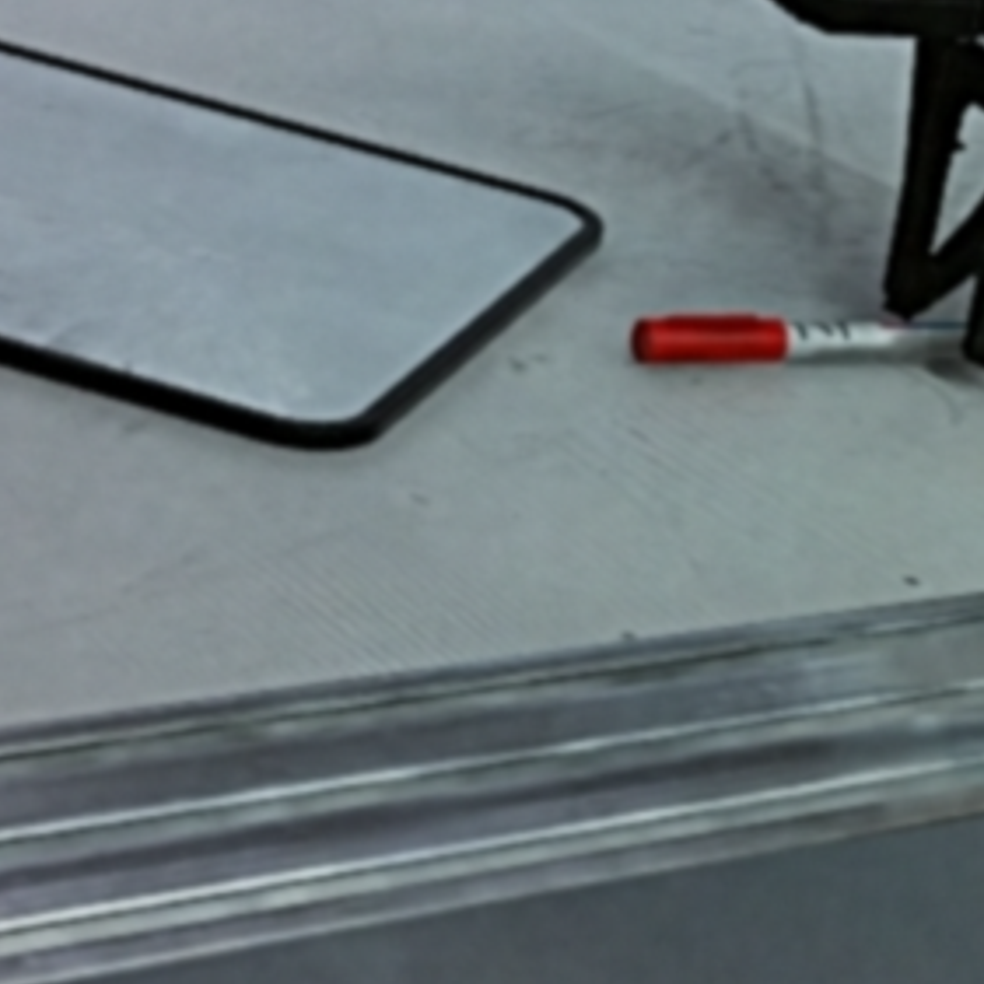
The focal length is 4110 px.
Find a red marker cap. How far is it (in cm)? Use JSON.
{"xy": [702, 341], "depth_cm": 107.8}
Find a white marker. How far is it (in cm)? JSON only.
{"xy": [933, 337], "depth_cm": 112.1}
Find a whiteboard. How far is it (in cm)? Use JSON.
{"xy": [383, 253], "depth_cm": 110.2}
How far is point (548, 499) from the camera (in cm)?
98.2
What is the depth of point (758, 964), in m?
0.77
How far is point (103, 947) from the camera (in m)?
0.72
